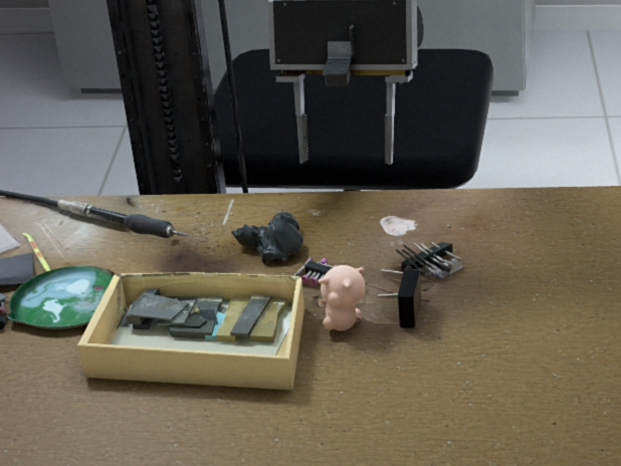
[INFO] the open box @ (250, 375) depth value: 151 cm
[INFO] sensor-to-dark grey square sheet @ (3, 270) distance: 174 cm
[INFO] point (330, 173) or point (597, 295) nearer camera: Point (597, 295)
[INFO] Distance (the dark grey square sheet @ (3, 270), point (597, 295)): 70 cm
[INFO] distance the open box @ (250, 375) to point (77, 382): 19 cm
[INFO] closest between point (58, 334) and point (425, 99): Point (58, 334)
